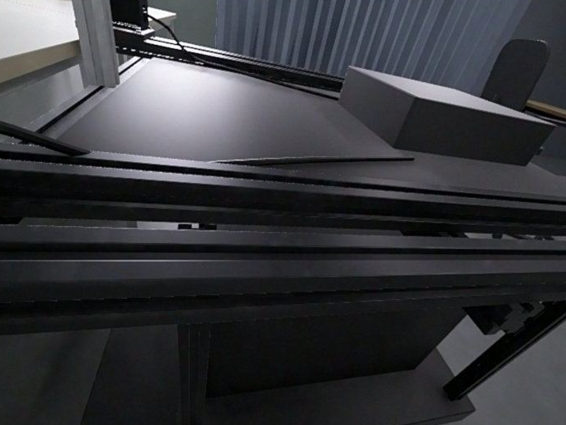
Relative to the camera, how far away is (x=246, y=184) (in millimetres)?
172

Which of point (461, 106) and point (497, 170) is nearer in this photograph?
point (461, 106)

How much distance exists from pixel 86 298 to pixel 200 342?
0.658ft

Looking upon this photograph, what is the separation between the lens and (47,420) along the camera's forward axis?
646mm

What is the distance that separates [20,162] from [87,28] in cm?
27.9

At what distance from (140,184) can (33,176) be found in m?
0.049

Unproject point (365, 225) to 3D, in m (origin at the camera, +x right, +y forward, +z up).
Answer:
(0.064, 0.208, -0.011)

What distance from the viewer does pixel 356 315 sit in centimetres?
44.8

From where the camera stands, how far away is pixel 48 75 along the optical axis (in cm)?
53.3

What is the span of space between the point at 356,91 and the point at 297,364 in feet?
1.684

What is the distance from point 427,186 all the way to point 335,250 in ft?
0.445

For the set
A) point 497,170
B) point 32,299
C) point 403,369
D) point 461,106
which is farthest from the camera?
point 403,369

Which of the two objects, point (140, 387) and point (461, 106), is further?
point (140, 387)

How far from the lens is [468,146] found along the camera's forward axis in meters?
0.398

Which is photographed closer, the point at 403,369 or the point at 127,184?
the point at 127,184

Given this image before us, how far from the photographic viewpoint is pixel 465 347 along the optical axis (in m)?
1.035

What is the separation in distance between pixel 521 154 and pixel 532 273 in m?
0.380

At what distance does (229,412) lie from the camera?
51.4cm

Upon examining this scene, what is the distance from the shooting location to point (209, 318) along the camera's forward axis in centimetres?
12.2

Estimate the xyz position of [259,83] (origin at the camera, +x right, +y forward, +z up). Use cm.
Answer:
(-4.5, 56.3, 26.1)

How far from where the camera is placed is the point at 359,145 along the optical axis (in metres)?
0.360

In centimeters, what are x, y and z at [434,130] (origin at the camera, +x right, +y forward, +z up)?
(20.7, 37.1, 11.1)

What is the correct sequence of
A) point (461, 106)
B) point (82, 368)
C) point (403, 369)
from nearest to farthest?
point (461, 106) < point (403, 369) < point (82, 368)
